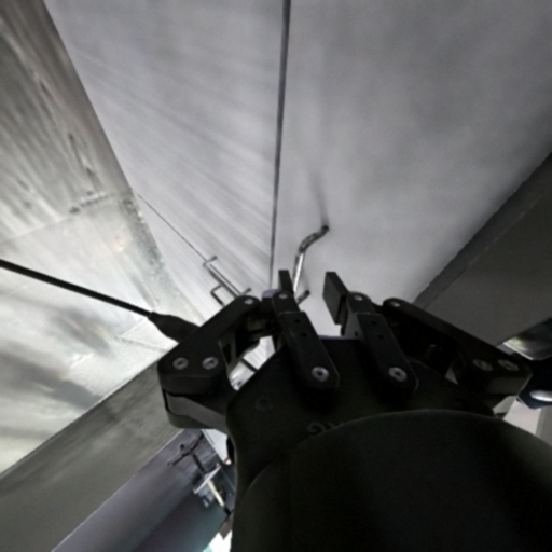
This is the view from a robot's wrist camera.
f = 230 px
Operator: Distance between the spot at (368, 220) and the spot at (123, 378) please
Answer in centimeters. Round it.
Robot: 158 centimeters
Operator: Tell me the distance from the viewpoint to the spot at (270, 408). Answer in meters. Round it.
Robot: 0.07 meters
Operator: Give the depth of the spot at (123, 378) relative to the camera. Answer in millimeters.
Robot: 1300 millimeters
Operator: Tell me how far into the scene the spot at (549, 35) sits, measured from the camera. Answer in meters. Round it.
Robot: 0.08 meters
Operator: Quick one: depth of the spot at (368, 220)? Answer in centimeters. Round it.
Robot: 17 centimeters
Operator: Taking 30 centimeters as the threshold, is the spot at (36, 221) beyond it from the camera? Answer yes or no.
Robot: yes
